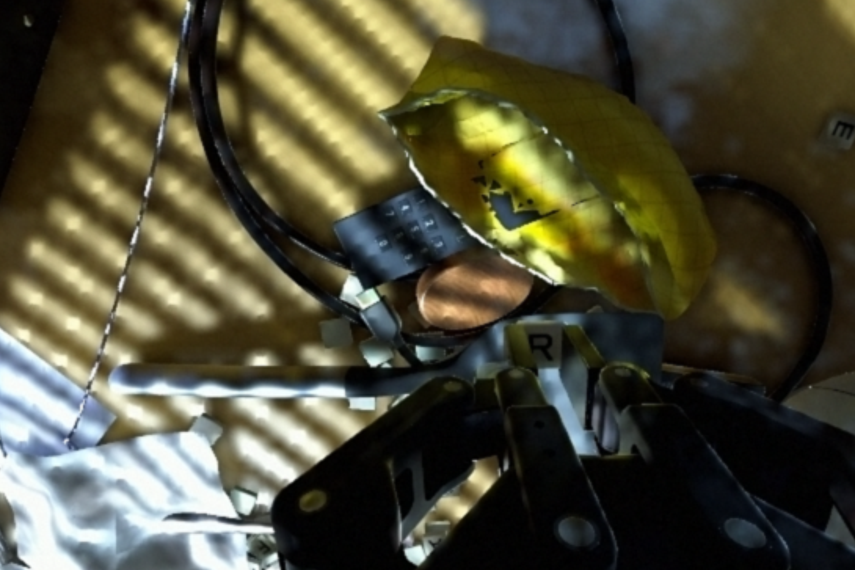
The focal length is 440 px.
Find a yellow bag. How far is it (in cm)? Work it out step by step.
Position in the image: (636, 204)
Edges: (500, 254), (616, 92)
Span in the image = sqrt((616 - 500)^2 + (254 - 92)^2) = 199 px
Actual span ≈ 10.3 cm
Distance = focal length * actual span / span in the image = 440 * 10.3 / 199 = 22.8 cm
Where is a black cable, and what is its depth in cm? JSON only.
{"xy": [212, 138], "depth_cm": 25.7}
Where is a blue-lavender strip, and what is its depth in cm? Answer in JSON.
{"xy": [32, 380], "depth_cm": 30.0}
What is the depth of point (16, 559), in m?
0.342
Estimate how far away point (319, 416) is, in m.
0.312
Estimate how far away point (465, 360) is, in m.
0.286
